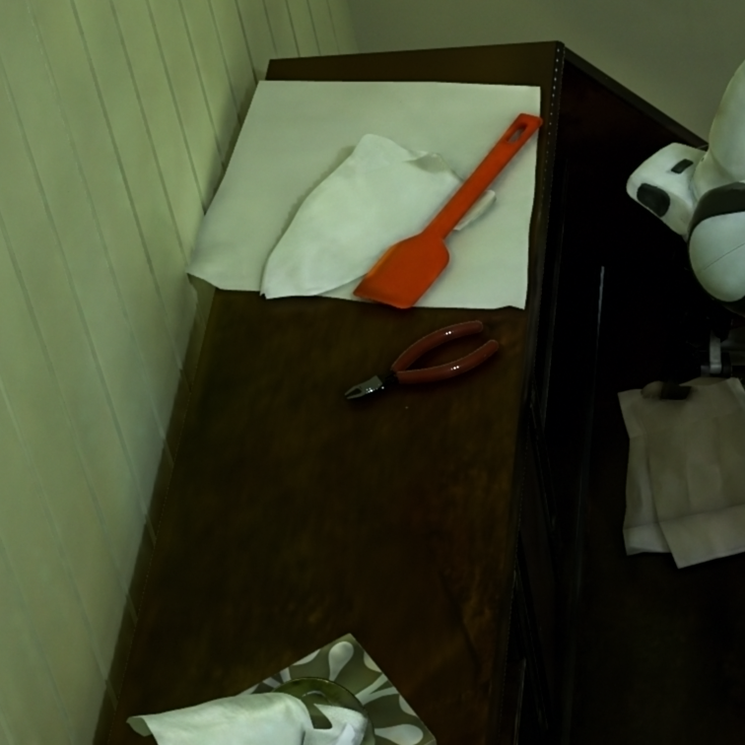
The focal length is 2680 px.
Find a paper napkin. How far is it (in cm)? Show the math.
Location: (694, 452)
Endpoints: (677, 400), (703, 561)
Apparent span = sqrt((703 - 677)^2 + (561 - 400)^2) = 163 px
Actual span: about 13.8 cm
Depth = focal length * actual span / apparent span = 2680 * 13.8 / 163 = 226.9 cm
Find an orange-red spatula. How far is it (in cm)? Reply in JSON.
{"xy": [404, 269], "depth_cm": 217.8}
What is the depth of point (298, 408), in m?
2.088
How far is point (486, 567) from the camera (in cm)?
192.7
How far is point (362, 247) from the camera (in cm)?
221.0
